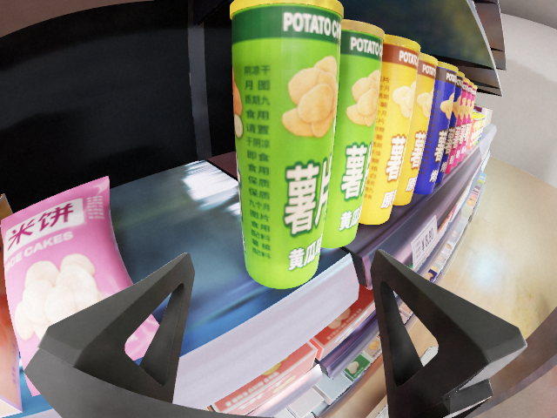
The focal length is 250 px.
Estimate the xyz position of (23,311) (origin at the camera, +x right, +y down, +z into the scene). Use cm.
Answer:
(-18.4, 7.4, 9.6)

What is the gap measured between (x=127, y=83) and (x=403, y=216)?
0.465 m

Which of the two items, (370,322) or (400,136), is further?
(370,322)

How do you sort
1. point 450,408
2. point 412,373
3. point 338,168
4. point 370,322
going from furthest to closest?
1. point 370,322
2. point 338,168
3. point 412,373
4. point 450,408

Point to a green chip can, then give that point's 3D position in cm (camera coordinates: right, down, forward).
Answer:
[277,64], at (-0.1, -7.5, 11.2)

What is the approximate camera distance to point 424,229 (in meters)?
0.309

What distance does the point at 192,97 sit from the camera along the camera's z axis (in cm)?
39.6

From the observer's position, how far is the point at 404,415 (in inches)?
2.38

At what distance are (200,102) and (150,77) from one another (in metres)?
0.107

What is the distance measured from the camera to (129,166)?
377 mm

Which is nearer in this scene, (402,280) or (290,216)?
(402,280)

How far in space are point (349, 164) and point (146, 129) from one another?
1.154 feet

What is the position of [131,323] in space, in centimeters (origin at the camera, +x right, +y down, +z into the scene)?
(-4.6, 3.6, 6.2)

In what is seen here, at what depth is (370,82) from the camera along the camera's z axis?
164 mm

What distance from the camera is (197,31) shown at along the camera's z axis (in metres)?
0.339

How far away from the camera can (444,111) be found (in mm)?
278

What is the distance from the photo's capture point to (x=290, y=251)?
0.178 metres
